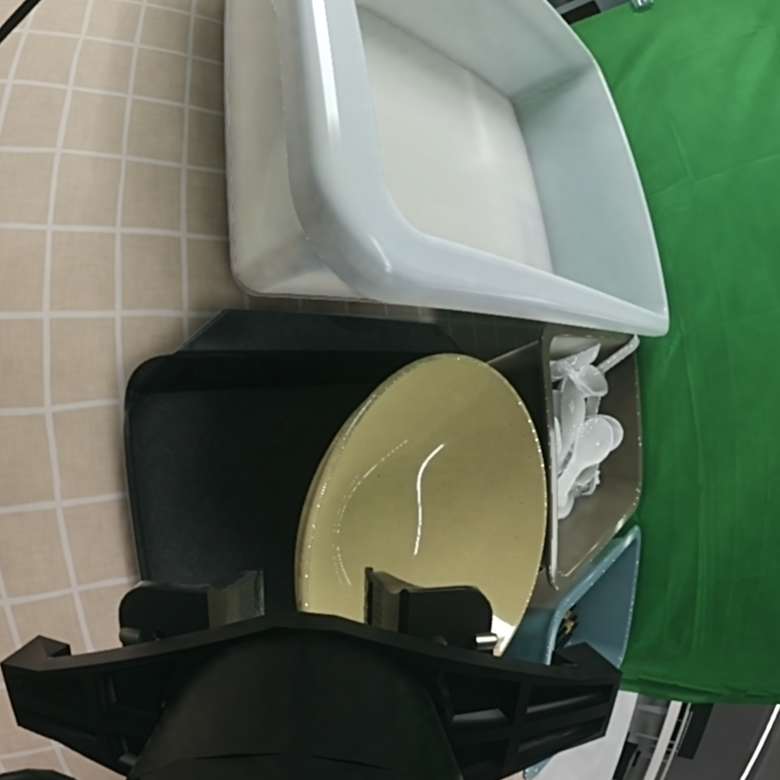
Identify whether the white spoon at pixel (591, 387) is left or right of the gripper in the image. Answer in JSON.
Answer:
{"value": "right"}
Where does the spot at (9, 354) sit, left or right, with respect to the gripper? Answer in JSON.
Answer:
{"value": "left"}
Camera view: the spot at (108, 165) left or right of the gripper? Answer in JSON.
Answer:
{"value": "left"}
